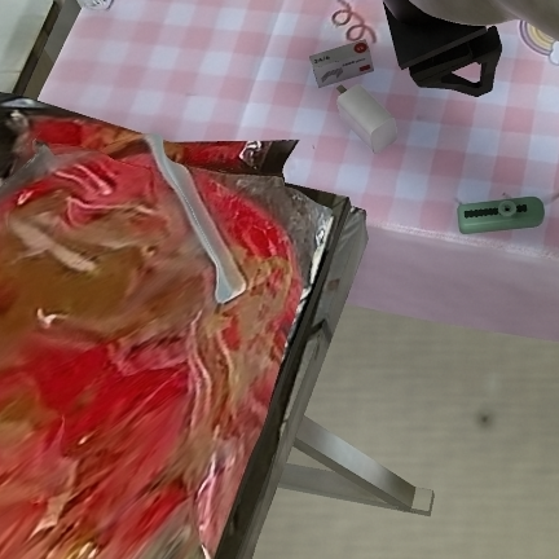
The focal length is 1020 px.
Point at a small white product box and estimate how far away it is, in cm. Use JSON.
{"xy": [331, 70], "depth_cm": 89.7}
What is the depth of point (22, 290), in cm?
78.2
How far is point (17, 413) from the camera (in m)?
0.741
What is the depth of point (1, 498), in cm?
71.5
